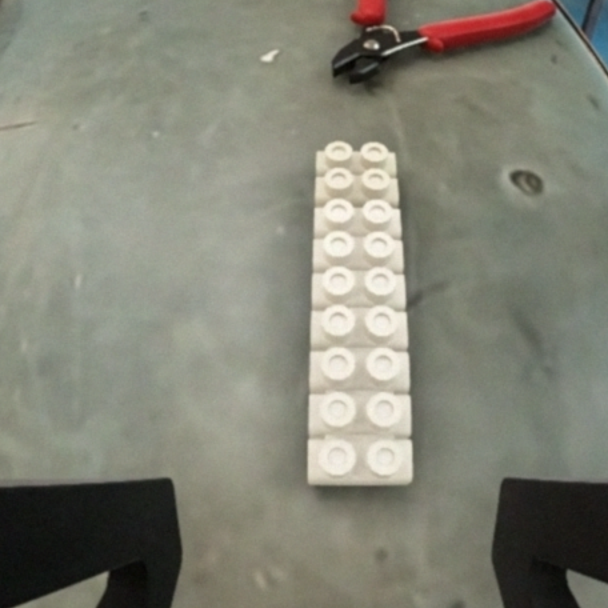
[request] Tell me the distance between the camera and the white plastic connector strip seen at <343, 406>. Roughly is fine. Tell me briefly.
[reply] Roughly 11 cm from the viewpoint.
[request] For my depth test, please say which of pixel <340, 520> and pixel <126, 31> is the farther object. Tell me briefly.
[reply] Pixel <126, 31>, I'd say.
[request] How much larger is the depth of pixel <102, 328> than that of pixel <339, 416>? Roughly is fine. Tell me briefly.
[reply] 3 cm farther.
